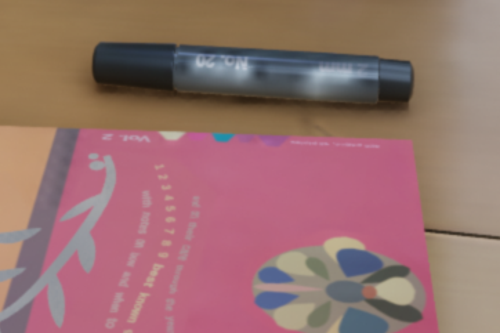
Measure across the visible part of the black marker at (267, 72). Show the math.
True span ~ 9.7 cm
Endpoints: (172, 67), (414, 82)
Span in pixels = sqrt((414 - 172)**2 + (82 - 67)**2) = 242 px
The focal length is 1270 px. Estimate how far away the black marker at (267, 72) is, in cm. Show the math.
Depth = focal length * true span / span in pixels = 1270 * 9.7 / 242 = 50.9 cm
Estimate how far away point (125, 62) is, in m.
0.527
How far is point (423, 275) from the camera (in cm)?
40.3
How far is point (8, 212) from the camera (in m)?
0.443
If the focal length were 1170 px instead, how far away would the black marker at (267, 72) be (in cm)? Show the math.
Depth = focal length * true span / span in pixels = 1170 * 9.7 / 242 = 46.9 cm
